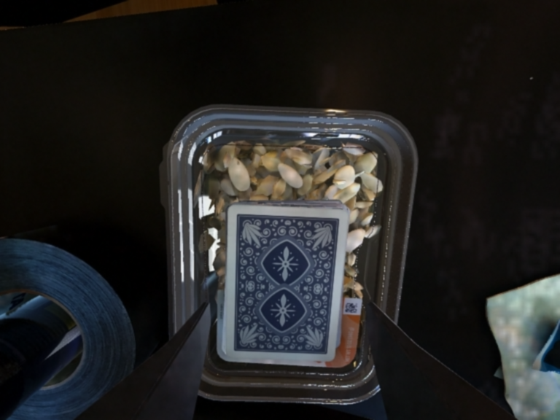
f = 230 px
Query: Estimate the sideways and vertical offset of pixel 428,36 from the gripper's line of sight. I need it in millimeters. Number only. Use signs: + is right and up.
Result: 114, 173
Query: How far is pixel 435,82 displaced vertically from the end effector's aim, in the end effector frame? I need it in millimeters. Number only. Use signs: + is up.
Result: 139
Query: I need to line up with pixel 435,82. How far sideways? I need it in millimeters. Number only. Count right as positive.
Result: 123
Query: Robot, how far up or down in your own frame do you need to shift to line up with pixel 88,157? I need it in millimeters. Number only. Positive means up.
Result: 79
Query: For the next grasp on pixel 88,157, shift left or shift right?
Result: left
Query: How far past the fingertips, in the pointing direction, is pixel 88,157? I need it in millimeters. Number only.
Result: 98
Query: find the forward offset of pixel 428,36 from the fingertips along the gripper's axis
I need it in millimeters. Number only.
Result: 101
